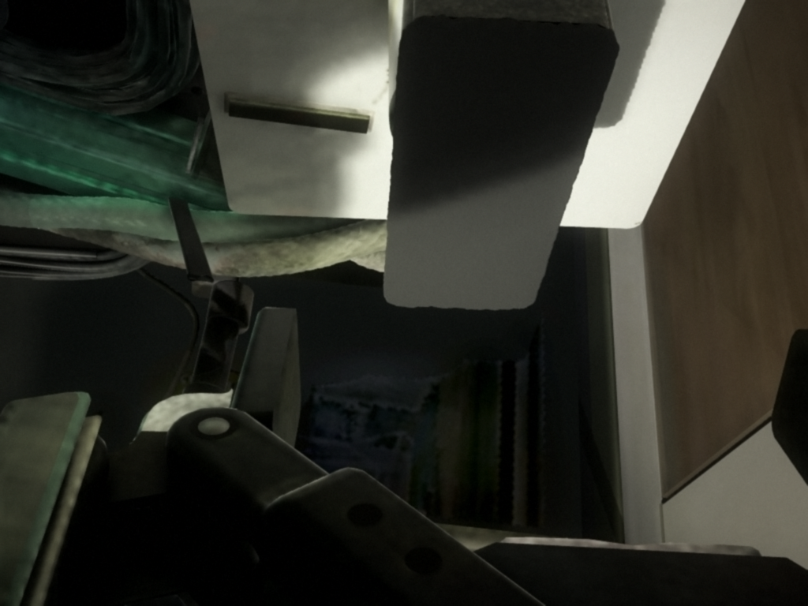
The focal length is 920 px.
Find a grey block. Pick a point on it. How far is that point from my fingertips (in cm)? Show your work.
Where the fingertips would meet: at (532, 330), depth ≈ 17.5 cm
Grey block: at (487, 80), depth ≈ 22.5 cm
Ahead = object depth − fingertip depth = 22.5 − 17.5 = 5.0 cm
Right of the fingertips ≈ -0.4 cm
Down from the fingertips ≈ -6.0 cm
Total distance = √(ahead² + right² + down²) = √(5.0² + (-0.4)² + (-6.0)²) = 7.8 cm
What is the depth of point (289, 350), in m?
0.146
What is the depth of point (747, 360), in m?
0.892
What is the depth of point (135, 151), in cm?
43.6
